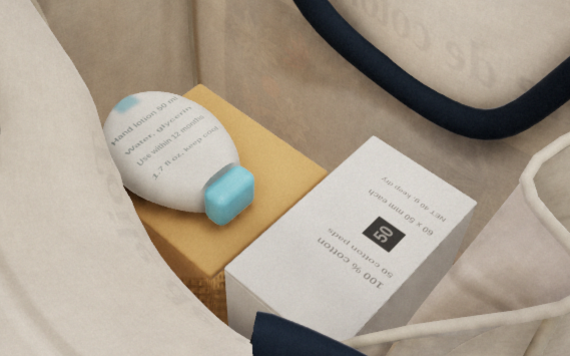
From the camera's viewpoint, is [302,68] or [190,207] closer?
[190,207]

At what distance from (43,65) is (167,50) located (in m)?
0.191

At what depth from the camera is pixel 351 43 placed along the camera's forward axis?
0.353m

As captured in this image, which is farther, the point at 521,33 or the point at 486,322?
the point at 521,33

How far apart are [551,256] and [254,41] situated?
29.7 cm

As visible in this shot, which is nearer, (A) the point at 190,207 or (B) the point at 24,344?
(B) the point at 24,344

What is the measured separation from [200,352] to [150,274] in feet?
0.166

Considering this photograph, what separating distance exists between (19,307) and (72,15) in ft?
0.676

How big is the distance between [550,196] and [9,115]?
0.558 feet

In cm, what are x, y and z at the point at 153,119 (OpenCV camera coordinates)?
(-6.1, -2.7, 33.5)

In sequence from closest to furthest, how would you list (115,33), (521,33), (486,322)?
(486,322) → (521,33) → (115,33)

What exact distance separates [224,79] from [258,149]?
0.118 m

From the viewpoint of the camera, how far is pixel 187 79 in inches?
19.05

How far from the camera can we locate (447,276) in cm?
18.9

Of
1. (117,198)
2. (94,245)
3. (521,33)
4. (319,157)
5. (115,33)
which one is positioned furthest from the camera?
(319,157)

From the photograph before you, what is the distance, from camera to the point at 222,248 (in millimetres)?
320

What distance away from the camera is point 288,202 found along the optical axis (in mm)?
337

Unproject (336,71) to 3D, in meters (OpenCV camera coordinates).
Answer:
(0.027, -0.057, 0.383)

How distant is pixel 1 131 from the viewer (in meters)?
0.235

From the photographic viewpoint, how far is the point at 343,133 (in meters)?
0.406

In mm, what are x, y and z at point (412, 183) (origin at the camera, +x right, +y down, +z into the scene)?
(57, 2, 321)

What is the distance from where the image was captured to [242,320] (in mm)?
312

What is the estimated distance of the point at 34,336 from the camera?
0.182 meters
